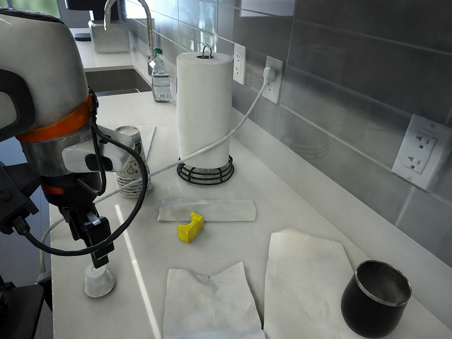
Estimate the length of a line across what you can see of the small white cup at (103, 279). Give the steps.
Physical span ≈ 5.4 cm
Endpoints: (85, 279), (114, 279)
Span in pixels = 114 - 85 = 29 px
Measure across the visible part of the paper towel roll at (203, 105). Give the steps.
Physical span ≈ 14.1 cm
Endpoints: (176, 105), (231, 105)
Span in pixels = 231 - 176 = 55 px
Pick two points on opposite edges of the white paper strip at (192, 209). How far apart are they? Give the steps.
Physical span ≈ 23.6 cm
Endpoints: (159, 209), (255, 209)
Span in pixels = 255 - 159 = 96 px
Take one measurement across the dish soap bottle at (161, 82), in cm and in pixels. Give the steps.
Physical span ≈ 22.5 cm
Endpoints: (161, 49), (161, 102)
Span in pixels = 102 - 49 = 53 px
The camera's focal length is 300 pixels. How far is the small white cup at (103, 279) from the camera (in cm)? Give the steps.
Distance from the camera = focal length × physical span / span in pixels = 300 × 5.4 / 29 = 55.9 cm
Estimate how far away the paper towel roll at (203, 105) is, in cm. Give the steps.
Distance from the camera = focal length × physical span / span in pixels = 300 × 14.1 / 55 = 76.9 cm
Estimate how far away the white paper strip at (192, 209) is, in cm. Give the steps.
Distance from the camera = focal length × physical span / span in pixels = 300 × 23.6 / 96 = 73.8 cm
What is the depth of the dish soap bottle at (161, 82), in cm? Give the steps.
Distance from the camera = focal length × physical span / span in pixels = 300 × 22.5 / 53 = 127.4 cm
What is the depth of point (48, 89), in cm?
31.9
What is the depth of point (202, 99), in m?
0.73
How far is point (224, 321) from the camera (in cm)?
50.9
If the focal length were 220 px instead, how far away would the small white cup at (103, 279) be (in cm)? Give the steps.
Distance from the camera = focal length × physical span / span in pixels = 220 × 5.4 / 29 = 41.0 cm
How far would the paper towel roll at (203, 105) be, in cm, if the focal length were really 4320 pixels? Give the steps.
Distance from the camera = focal length × physical span / span in pixels = 4320 × 14.1 / 55 = 1107.5 cm
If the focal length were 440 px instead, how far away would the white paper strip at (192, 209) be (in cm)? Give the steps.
Distance from the camera = focal length × physical span / span in pixels = 440 × 23.6 / 96 = 108.2 cm
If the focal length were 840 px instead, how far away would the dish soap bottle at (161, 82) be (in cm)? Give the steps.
Distance from the camera = focal length × physical span / span in pixels = 840 × 22.5 / 53 = 356.6 cm
